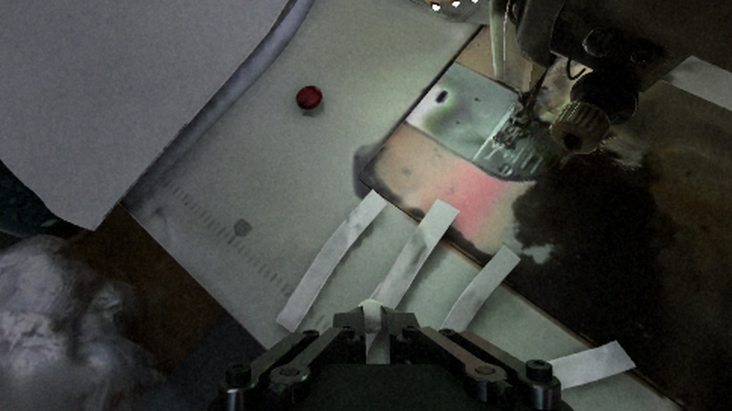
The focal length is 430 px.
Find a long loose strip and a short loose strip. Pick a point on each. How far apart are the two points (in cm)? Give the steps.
Long loose strip: pixel (415, 254), depth ≈ 25.8 cm
Short loose strip: pixel (313, 278), depth ≈ 26.4 cm
Gap across the image ≈ 6.3 cm
Depth gap = 26.4 − 25.8 = 0.6 cm
Total distance = √(gap across the image² + depth gap²) = √(6.3² + 0.6²) = 6.3 cm
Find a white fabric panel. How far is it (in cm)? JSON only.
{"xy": [74, 11], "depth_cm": 38.2}
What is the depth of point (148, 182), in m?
0.31
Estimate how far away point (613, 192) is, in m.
0.27
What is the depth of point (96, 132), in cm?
31.8
